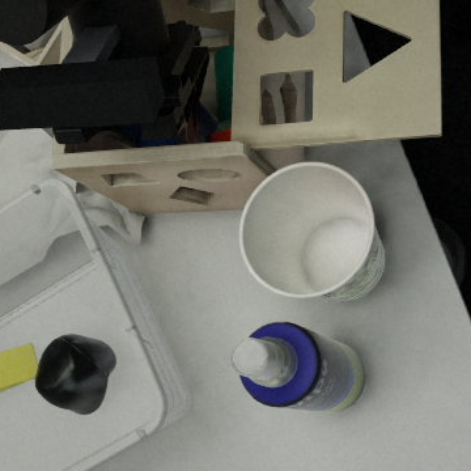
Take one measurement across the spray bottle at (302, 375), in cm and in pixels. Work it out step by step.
True size ≈ 4.8 cm
Opposite edges: (295, 409), (313, 331)
Apparent size = √((313 − 295)² + (409 − 331)²) = 80 px
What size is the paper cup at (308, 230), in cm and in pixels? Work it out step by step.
True size ≈ 8.9 cm
Opposite edges: (239, 230), (376, 230)
Apparent size = 376 − 239 = 137 px
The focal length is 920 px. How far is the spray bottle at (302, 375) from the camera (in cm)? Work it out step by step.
Depth = focal length × true size ÷ apparent size = 920 × 4.8 ÷ 80 = 55.2 cm
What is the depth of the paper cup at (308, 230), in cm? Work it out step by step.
Depth = focal length × true size ÷ apparent size = 920 × 8.9 ÷ 137 = 59.8 cm
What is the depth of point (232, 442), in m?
0.685
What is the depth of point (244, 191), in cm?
66.3
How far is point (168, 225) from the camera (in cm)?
74.1
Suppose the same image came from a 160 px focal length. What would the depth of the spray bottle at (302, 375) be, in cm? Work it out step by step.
Depth = focal length × true size ÷ apparent size = 160 × 4.8 ÷ 80 = 9.6 cm
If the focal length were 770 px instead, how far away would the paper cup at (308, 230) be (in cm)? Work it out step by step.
Depth = focal length × true size ÷ apparent size = 770 × 8.9 ÷ 137 = 50.0 cm
